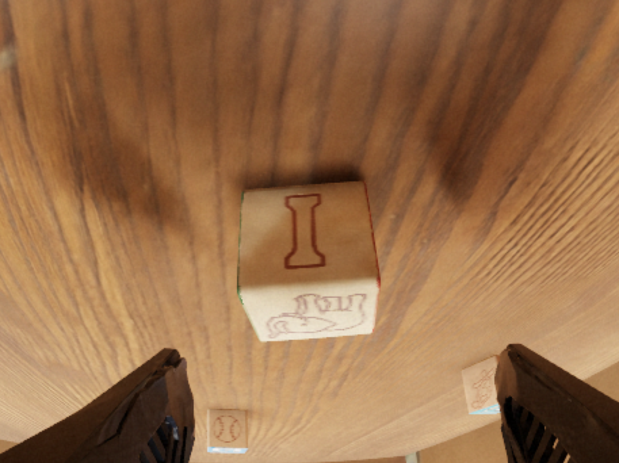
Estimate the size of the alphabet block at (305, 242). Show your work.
Real size ≈ 3.9 cm
Endpoints: (301, 185), (312, 338)
Apparent size = √((312 − 301)² + (338 − 185)²) = 153 px
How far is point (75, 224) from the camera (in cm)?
11.2
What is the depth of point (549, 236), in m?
0.14
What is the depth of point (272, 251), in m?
0.10
